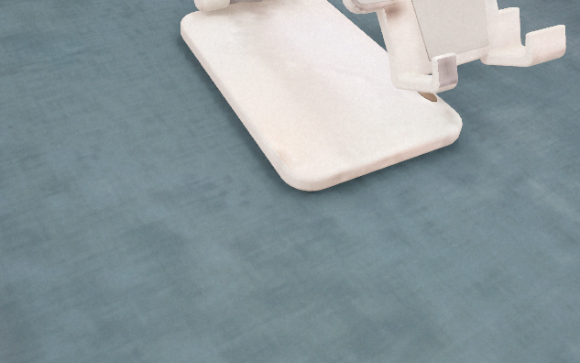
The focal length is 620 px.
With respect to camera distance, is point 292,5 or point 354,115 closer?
point 354,115

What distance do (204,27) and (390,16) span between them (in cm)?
9.7

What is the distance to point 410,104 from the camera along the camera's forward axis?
22.9 centimetres

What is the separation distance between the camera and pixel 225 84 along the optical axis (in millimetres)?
228

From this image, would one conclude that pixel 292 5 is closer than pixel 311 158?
No

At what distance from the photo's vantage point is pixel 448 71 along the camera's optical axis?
17.5 centimetres

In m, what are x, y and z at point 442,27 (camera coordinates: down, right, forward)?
(-0.048, 0.047, 0.193)

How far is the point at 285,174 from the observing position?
200 mm

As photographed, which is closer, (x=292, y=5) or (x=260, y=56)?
(x=260, y=56)

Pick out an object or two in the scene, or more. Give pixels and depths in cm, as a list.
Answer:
- white phone stand (307, 67): 24.1 cm

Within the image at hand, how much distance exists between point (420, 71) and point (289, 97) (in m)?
0.05

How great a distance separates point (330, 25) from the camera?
26.5 centimetres

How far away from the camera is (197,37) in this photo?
0.25m

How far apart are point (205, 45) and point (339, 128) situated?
68 mm

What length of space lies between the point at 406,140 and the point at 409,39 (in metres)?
0.04

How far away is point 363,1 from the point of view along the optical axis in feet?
0.58

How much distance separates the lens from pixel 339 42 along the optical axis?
10.07 inches

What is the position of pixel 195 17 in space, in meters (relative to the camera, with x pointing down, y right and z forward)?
(-0.068, -0.039, 0.259)
